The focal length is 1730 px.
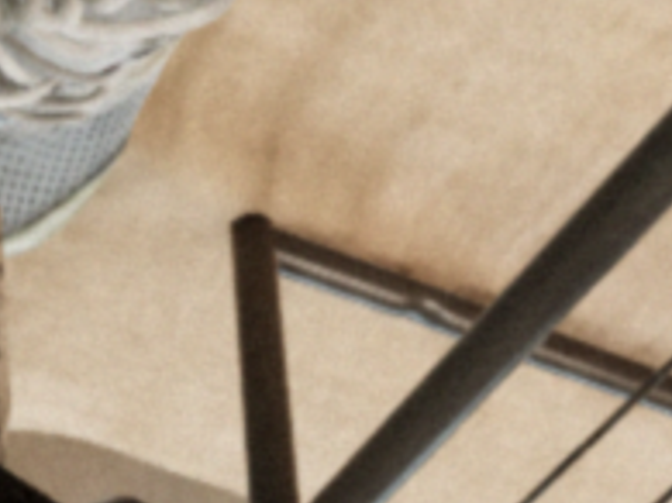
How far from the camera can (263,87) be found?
0.509 m

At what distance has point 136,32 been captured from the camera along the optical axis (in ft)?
1.136

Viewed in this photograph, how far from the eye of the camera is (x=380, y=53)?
50.5 centimetres

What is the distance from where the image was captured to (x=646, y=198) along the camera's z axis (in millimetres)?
355

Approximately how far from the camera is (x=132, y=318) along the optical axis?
57.4 centimetres

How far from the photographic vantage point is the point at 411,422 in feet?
1.316

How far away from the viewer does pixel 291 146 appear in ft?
1.724

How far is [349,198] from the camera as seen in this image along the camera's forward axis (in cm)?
54.2
